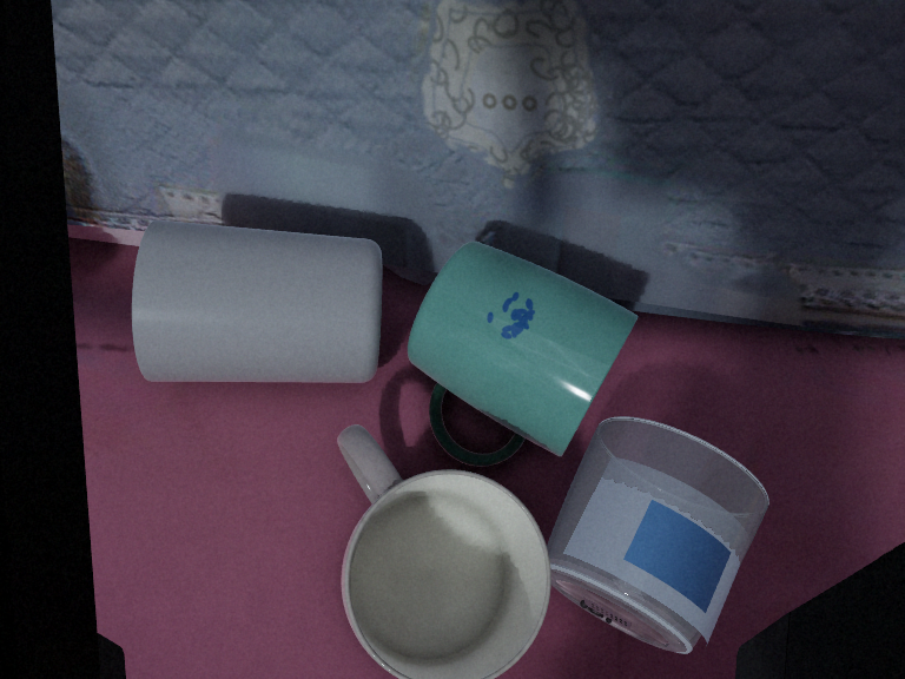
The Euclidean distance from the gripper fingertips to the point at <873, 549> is 396 mm.
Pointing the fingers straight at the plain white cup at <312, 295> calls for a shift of 62 mm left and 30 mm up.
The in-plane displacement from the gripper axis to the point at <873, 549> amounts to 237 mm right and 115 mm down.
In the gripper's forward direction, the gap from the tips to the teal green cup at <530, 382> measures 234 mm.
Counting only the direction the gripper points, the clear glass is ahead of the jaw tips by 216 mm.
